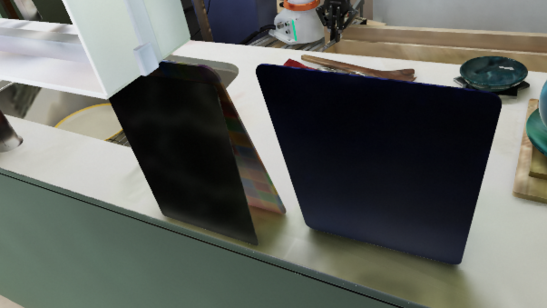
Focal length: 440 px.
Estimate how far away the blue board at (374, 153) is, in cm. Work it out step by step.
True span ≈ 22.9 cm
Edge pixels: (273, 128), (482, 181)
Span in pixels = √((482 - 273)² + (181 - 128)²) = 216 px
Distance from the camera = focal length · true span / span in pixels = 440 · 22.9 / 216 = 46.6 cm
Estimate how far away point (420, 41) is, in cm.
130.2
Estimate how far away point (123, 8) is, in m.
0.36
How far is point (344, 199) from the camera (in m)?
0.57
